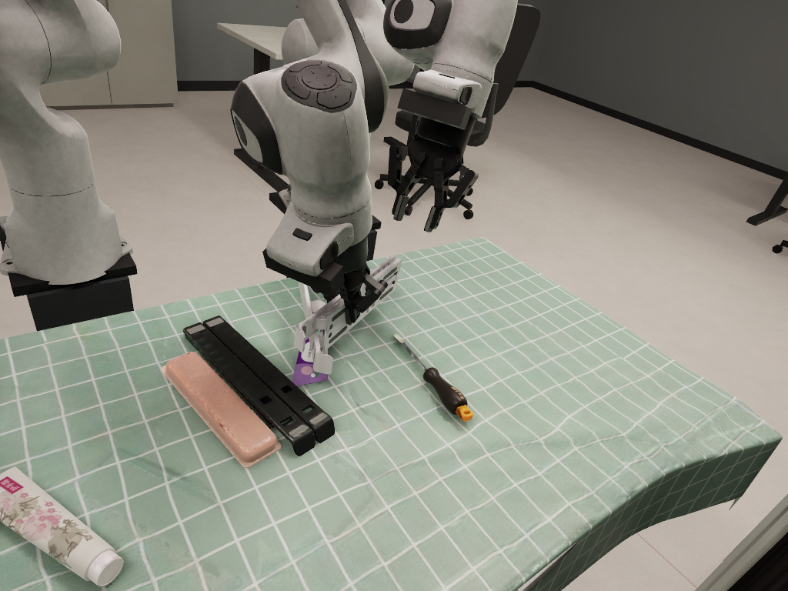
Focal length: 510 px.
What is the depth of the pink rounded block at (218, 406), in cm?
60.2
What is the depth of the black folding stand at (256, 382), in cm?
69.8
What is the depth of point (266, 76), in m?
0.522
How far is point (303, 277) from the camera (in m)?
0.566
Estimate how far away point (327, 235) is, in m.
0.541
